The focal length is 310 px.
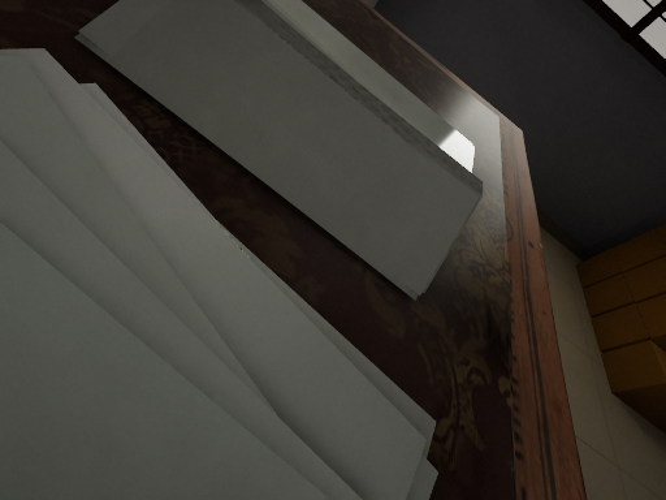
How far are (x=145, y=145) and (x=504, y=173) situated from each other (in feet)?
1.367

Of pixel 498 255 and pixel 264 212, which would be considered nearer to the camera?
pixel 264 212

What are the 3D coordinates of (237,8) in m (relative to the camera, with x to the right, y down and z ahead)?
(-0.062, -0.157, 0.202)

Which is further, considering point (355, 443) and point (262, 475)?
point (355, 443)

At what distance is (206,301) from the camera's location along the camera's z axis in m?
0.127

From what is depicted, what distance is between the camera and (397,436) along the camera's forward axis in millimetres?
135

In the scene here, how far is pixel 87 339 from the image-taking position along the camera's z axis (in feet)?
0.314

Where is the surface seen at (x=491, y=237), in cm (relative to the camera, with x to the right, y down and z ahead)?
(15.1, -1.2, 29.7)

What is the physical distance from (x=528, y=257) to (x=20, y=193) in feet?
1.223

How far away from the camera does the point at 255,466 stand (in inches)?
3.87

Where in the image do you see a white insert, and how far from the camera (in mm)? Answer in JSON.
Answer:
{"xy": [268, 337], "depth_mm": 131}

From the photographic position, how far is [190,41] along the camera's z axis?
191 millimetres

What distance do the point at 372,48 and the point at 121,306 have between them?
45.8cm

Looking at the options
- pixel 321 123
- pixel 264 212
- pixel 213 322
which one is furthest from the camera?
pixel 321 123

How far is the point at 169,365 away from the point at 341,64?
0.250 meters

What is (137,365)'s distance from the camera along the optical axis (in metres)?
0.098

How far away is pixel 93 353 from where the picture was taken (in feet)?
0.310

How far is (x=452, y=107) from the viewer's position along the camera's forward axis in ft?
1.511
